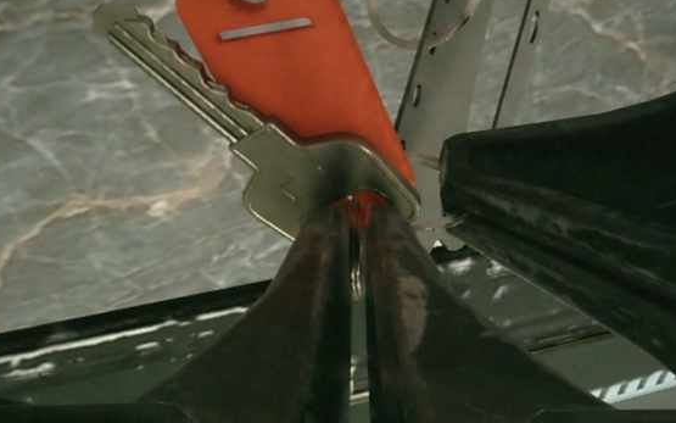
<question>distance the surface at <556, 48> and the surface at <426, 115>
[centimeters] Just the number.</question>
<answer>13.7</answer>
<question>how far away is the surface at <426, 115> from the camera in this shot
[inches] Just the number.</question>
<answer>7.1</answer>
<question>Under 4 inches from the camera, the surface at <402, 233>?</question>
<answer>nope</answer>
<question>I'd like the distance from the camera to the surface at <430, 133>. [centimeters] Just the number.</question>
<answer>18.4</answer>
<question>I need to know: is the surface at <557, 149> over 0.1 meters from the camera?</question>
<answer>yep</answer>
